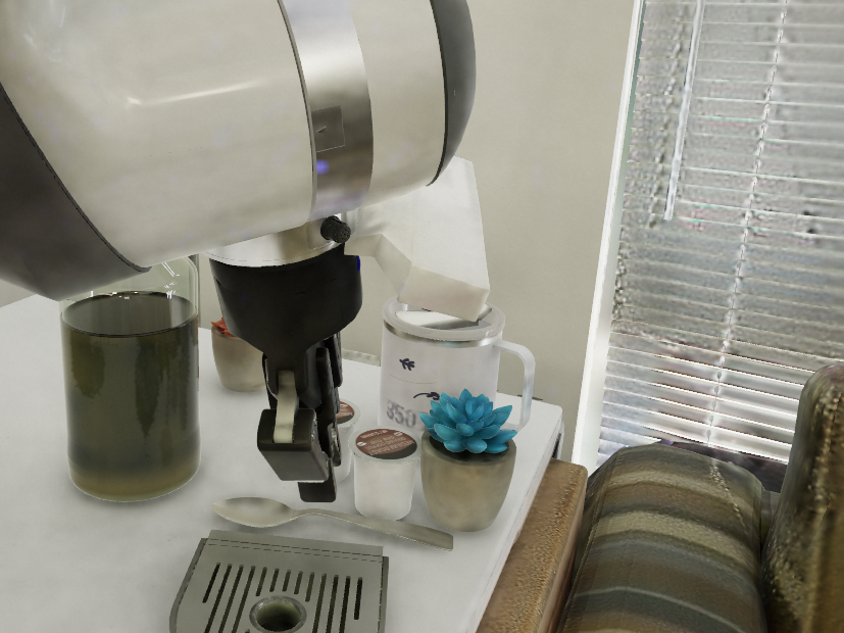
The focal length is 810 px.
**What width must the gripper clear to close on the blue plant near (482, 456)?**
About 5.9 cm

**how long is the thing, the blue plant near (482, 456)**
About 8.9 cm

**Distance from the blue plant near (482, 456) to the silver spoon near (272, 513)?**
About 13.9 cm

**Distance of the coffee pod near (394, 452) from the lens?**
About 51.6 cm

